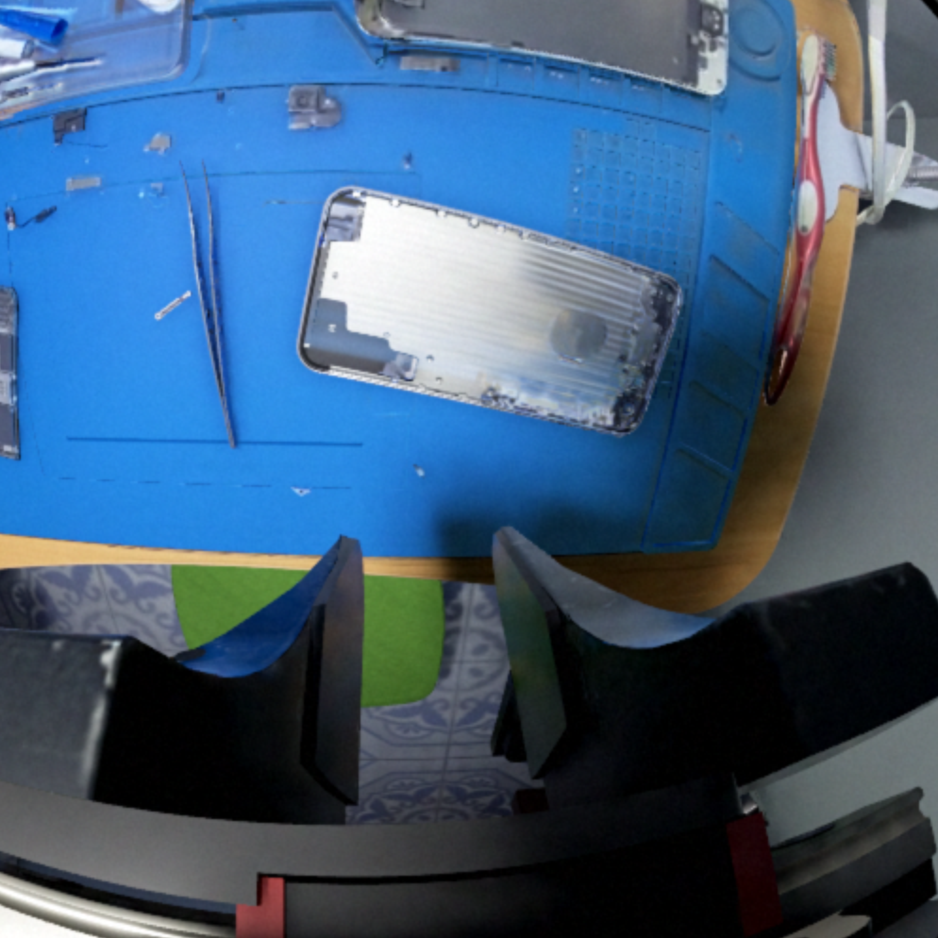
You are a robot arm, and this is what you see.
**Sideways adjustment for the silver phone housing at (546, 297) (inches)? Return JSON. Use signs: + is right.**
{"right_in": 2.3}

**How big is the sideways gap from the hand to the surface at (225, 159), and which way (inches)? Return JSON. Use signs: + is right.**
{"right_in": -2.8}

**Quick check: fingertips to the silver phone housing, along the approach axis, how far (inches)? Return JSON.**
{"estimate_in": 4.5}

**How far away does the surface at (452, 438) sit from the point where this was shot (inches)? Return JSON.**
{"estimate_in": 9.9}

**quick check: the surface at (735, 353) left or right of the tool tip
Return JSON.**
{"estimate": "right"}

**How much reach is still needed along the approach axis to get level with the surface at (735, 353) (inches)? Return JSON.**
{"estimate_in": 4.2}

